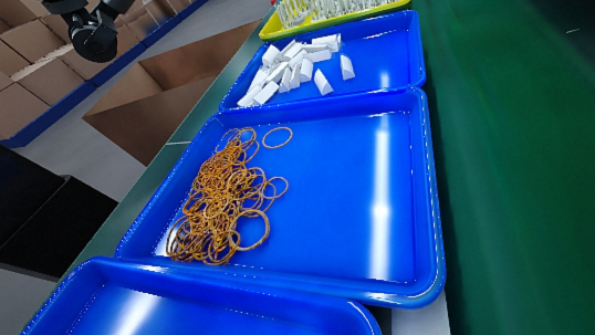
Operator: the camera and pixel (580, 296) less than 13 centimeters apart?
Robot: no
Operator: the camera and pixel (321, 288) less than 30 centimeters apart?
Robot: yes
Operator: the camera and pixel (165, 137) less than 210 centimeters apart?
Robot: yes
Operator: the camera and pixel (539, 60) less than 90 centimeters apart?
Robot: yes
